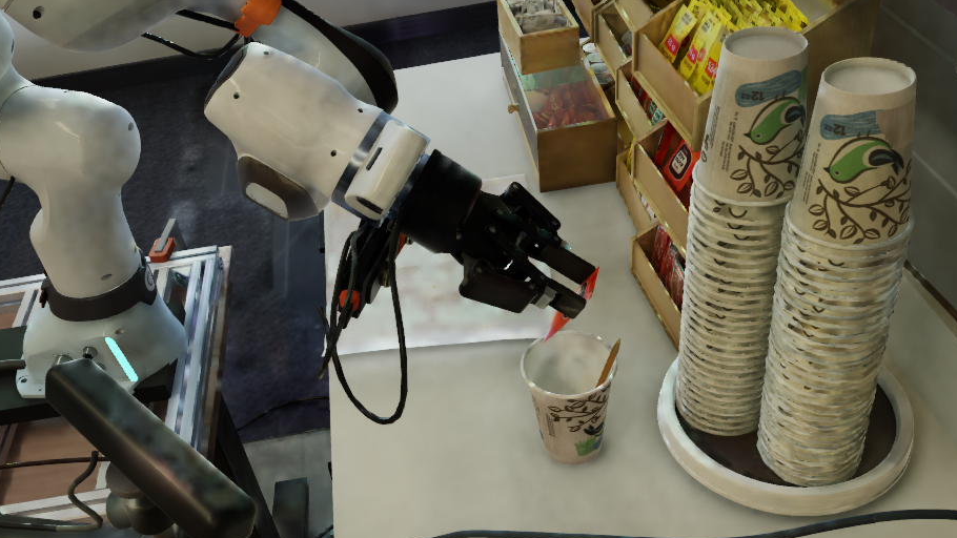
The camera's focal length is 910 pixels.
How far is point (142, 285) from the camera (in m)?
1.139
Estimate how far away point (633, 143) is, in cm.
99.4
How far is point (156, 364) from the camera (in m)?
1.185
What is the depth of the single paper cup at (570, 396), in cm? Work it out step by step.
Physical size ≈ 7.6 cm
Opposite edges: (534, 408), (610, 385)
Size in pixels = √((610 − 534)² + (408 − 385)²) = 79 px
Distance from the camera = focal length × physical size ÷ size in pixels = 910 × 7.6 ÷ 79 = 87.5 cm
